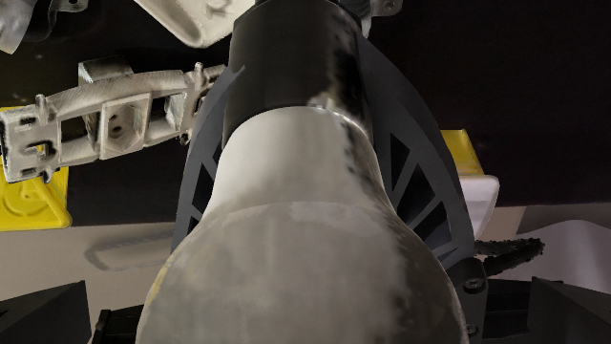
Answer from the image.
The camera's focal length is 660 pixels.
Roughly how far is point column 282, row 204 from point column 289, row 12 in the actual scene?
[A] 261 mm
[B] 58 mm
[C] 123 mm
B
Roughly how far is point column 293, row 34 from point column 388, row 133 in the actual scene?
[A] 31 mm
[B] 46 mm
A
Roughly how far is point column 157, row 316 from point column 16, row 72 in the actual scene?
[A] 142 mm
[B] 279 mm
B
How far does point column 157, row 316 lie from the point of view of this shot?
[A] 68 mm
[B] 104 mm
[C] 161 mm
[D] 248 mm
B
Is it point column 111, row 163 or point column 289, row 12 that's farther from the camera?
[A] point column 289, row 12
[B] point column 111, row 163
B
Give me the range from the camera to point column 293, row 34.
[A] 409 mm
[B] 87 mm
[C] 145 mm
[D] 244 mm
C
